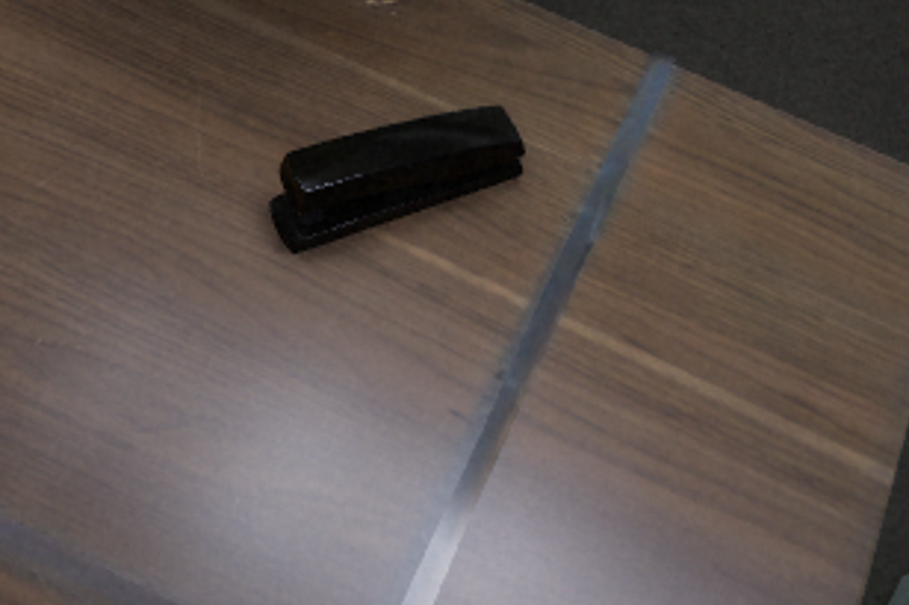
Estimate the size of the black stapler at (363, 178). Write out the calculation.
True size: about 15.3 cm
Edges: (271, 209), (516, 128)
Size in the image = sqrt((516 - 271)^2 + (209 - 128)^2) = 258 px
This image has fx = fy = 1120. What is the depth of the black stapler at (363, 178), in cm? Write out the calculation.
Depth = focal length * true size / size in the image = 1120 * 15.3 / 258 = 66.4 cm
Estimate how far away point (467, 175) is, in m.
0.688
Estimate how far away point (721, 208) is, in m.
0.712
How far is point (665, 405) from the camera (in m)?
0.638
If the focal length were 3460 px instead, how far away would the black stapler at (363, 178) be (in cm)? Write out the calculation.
Depth = focal length * true size / size in the image = 3460 * 15.3 / 258 = 205.2 cm
